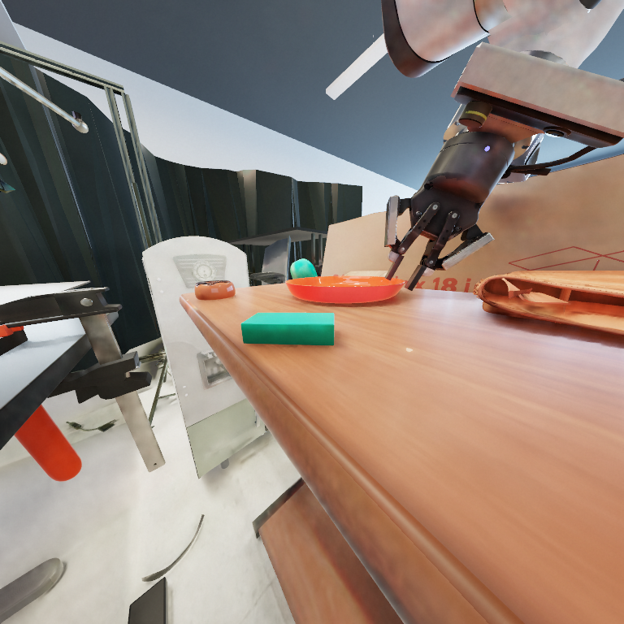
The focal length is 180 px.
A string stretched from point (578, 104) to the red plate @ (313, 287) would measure 24.0 centimeters.
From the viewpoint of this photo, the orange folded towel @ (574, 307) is 12.6 centimeters away.
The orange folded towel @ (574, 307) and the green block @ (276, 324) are 20.3 centimeters apart.
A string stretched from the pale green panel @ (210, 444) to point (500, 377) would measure 83.1 centimeters.
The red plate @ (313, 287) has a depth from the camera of 22.4 centimeters.
